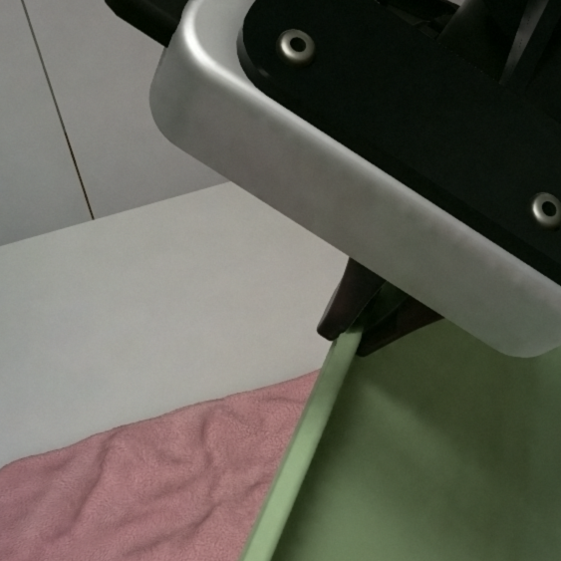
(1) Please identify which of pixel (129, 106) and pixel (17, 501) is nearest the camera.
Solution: pixel (17, 501)
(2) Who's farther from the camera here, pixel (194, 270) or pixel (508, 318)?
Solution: pixel (194, 270)
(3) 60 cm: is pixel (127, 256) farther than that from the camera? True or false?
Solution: true
